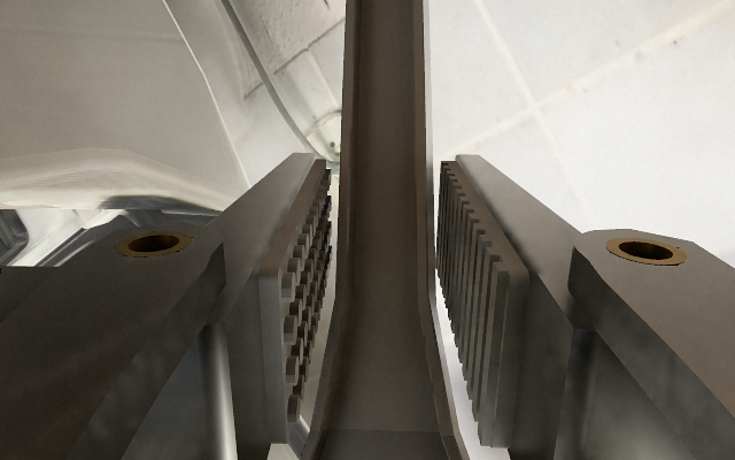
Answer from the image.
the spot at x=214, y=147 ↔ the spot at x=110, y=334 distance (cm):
48
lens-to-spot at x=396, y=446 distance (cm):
8
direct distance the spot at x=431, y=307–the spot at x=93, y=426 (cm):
6
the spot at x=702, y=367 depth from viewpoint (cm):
3
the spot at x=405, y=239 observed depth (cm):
9
